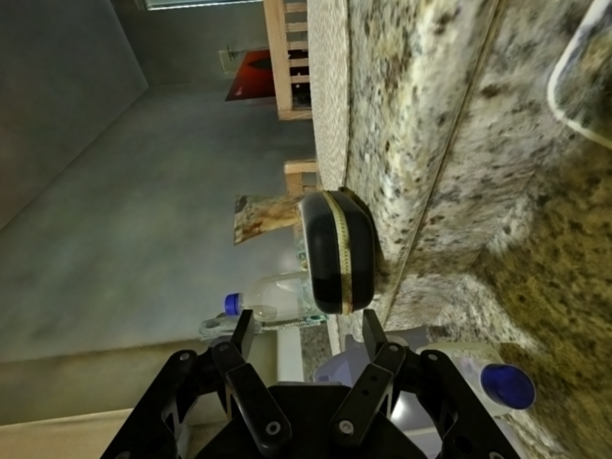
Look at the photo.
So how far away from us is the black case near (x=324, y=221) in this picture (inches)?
8.4
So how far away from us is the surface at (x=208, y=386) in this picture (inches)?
5.2
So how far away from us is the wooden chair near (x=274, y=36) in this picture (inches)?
30.2
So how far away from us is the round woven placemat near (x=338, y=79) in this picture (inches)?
10.7
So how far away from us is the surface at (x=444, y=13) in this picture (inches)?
4.3
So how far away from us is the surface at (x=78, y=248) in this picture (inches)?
55.5
